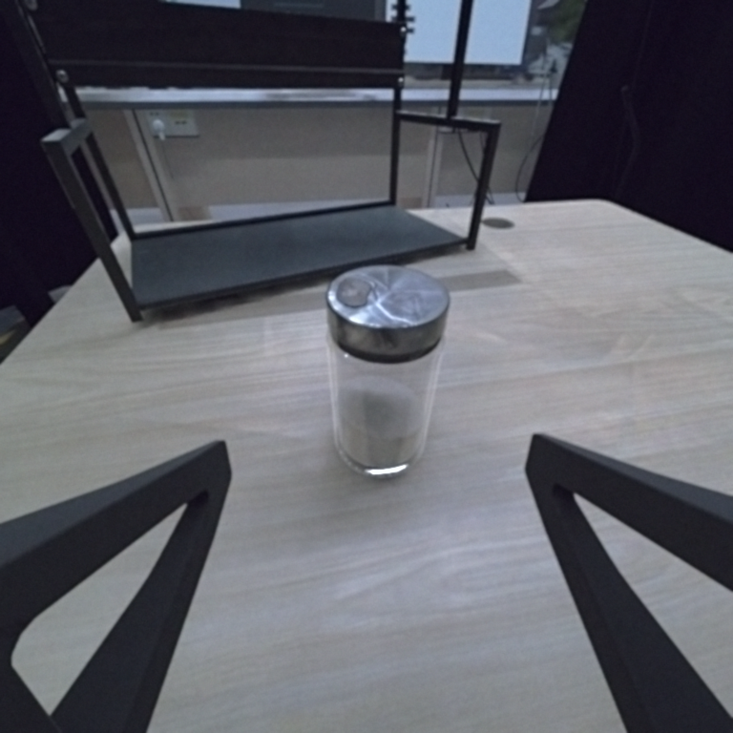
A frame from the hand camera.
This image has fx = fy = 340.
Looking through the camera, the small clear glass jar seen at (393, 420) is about 16.7 cm away.
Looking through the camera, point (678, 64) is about 114.8 cm away.
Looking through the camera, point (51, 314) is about 32.9 cm away.
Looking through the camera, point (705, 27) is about 105.9 cm away.
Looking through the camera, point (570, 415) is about 23.9 cm away.
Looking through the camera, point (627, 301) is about 35.7 cm away.
